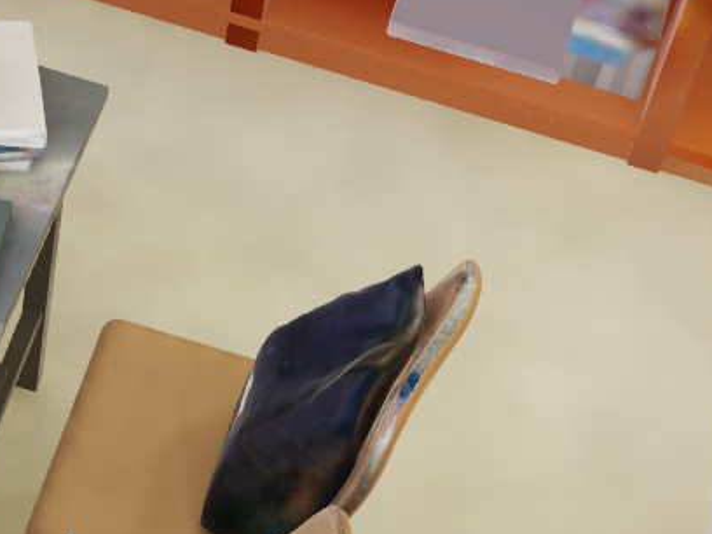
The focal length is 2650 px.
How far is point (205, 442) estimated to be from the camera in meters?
4.080

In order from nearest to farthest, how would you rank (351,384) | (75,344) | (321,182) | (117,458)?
(351,384), (117,458), (75,344), (321,182)

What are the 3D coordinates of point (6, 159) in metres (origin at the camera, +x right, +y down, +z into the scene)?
(-0.515, -0.158, 3.937)

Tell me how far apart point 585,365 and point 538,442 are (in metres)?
0.205

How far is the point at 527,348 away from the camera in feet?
15.960

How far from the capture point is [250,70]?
5.170 metres

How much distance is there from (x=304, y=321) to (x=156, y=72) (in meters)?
1.345

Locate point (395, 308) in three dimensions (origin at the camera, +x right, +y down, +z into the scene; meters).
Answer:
(0.056, 0.059, 3.788)

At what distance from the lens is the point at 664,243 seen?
16.644 feet

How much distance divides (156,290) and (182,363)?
2.161 ft

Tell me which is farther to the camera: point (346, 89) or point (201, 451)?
point (346, 89)

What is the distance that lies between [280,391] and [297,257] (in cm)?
110.1

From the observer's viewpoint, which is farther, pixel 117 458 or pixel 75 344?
pixel 75 344

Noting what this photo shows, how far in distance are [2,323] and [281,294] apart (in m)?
1.126

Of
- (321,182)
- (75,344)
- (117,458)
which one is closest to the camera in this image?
(117,458)

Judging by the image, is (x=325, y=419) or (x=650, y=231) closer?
(x=325, y=419)

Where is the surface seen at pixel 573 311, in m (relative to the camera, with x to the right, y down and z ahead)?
(0.405, 0.083, 4.935)

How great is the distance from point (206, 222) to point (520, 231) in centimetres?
59.9

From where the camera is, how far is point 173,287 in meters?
4.818

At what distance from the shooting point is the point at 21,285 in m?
3.832

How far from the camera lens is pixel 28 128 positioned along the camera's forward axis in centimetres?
389.3

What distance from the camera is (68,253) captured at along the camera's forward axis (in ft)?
15.832

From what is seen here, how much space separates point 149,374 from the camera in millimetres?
4141
